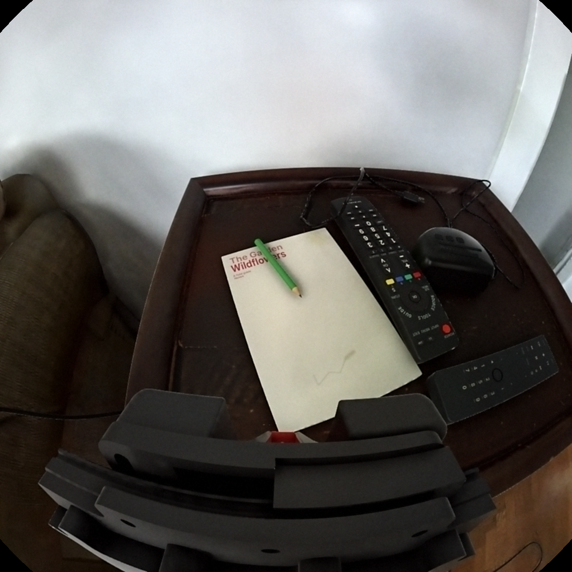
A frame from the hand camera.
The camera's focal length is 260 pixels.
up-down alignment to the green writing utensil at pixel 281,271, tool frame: 6.6 centimeters up
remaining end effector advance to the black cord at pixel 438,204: 24.7 centimeters
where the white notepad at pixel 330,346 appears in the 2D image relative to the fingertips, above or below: Above
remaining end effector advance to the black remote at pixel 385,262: 13.2 centimeters
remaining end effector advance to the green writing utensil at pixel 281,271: 13.7 centimeters
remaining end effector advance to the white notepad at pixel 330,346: 7.9 centimeters
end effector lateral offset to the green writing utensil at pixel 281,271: 0.3 centimeters to the left
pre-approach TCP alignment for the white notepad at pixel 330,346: 3.9 centimeters to the right and 1.8 centimeters up
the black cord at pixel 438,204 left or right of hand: Right
